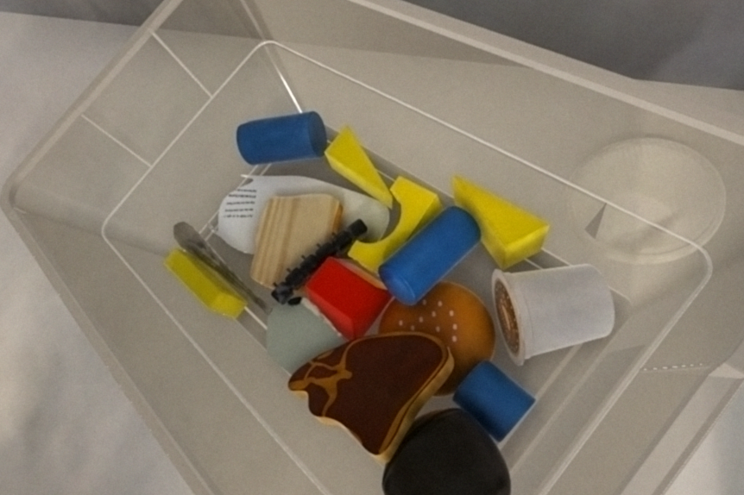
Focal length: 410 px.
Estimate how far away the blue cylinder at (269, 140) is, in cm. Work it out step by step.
Real span ~ 6.6 cm
Endpoints: (237, 146), (326, 132)
Apparent span = sqrt((326 - 237)**2 + (146 - 132)**2) = 90 px
Depth = focal length * real span / apparent span = 410 * 6.6 / 90 = 30.1 cm
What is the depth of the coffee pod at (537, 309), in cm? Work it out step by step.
Real span ~ 5.6 cm
Endpoints: (497, 320), (610, 291)
Apparent span = sqrt((610 - 497)**2 + (320 - 291)**2) = 117 px
Depth = focal length * real span / apparent span = 410 * 5.6 / 117 = 19.6 cm
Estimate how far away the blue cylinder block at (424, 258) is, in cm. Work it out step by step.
Real span ~ 6.3 cm
Endpoints: (389, 292), (471, 215)
Apparent span = sqrt((471 - 389)**2 + (292 - 215)**2) = 112 px
Depth = focal length * real span / apparent span = 410 * 6.3 / 112 = 23.1 cm
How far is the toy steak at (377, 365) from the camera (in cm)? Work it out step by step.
Real span ~ 5.9 cm
Endpoints: (335, 425), (401, 332)
Apparent span = sqrt((401 - 335)**2 + (425 - 332)**2) = 114 px
Depth = focal length * real span / apparent span = 410 * 5.9 / 114 = 21.2 cm
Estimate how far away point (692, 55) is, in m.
0.231
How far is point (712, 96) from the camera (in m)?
0.241
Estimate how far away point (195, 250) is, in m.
0.293
